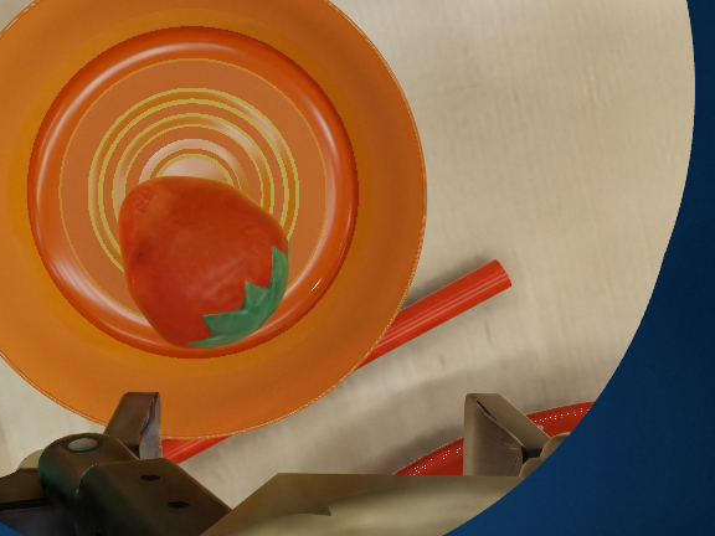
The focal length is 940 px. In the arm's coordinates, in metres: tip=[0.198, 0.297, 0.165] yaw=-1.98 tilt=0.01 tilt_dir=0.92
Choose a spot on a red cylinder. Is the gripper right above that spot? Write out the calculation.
Red cylinder: pixel (456, 293)
Going straight down, the gripper lands at: (290, 346)
Gap right in the image ≈ 0.048 m
Gap up in the image ≈ 0.015 m
Image right, in the arm's axes = (cos(yaw), sin(yaw)) = (cos(-1.98), sin(-1.98)) = (-0.398, -0.917)
Image up, in the arm's axes = (-sin(yaw), cos(yaw)) = (0.917, -0.398)
Move = gap right × image right + gap up × image up = 0.048 × (-0.398, -0.917) + 0.015 × (0.917, -0.398) = (-0.005, -0.050) m
Goal = tip + move = (0.198, 0.297) + (-0.005, -0.050) = (0.193, 0.247) m
Distance to move = √((-0.005)² + (-0.050)²) = 0.050 m
Lined up (within 0.02 m)? 0.050 ≥ 0.02, so no
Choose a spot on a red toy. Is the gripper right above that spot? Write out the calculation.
Red toy: pixel (237, 273)
Going straight down, the gripper lands at: (290, 346)
Gap right in the image ≈ -0.014 m
Gap up in the image ≈ 0.025 m
Image right, in the arm's axes = (cos(yaw), sin(yaw)) = (cos(-1.98), sin(-1.98)) = (-0.398, -0.917)
Image up, in the arm's axes = (-sin(yaw), cos(yaw)) = (0.917, -0.398)
Move = gap right × image right + gap up × image up = -0.014 × (-0.398, -0.917) + 0.025 × (0.917, -0.398) = (0.028, 0.003) m
Goal = tip + move = (0.198, 0.297) + (0.028, 0.003) = (0.226, 0.300) m
Distance to move = √(0.028² + 0.003²) = 0.028 m
Lined up (within 0.02 m)? 0.028 ≥ 0.02, so no
